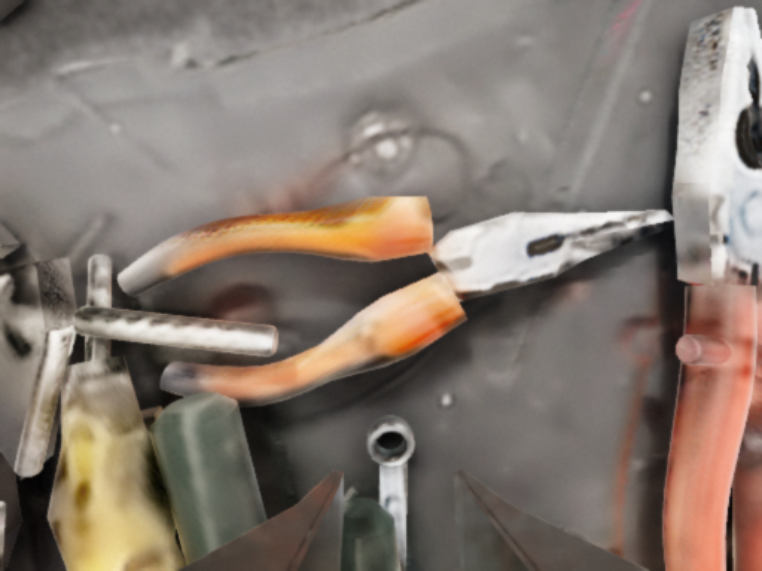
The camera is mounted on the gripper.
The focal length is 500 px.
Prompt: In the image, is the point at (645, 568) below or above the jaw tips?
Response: Below.

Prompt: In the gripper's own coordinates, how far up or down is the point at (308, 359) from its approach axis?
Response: 33 mm up.

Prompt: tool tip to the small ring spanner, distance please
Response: 39 mm.

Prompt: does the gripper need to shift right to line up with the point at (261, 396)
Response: No.

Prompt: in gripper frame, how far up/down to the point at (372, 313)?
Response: 46 mm up.

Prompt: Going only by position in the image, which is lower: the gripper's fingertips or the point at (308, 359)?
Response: The gripper's fingertips.

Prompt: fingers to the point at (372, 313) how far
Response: 47 mm.

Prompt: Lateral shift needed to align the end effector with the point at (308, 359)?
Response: 25 mm left.

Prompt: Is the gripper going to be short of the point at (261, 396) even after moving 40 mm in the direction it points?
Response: No.

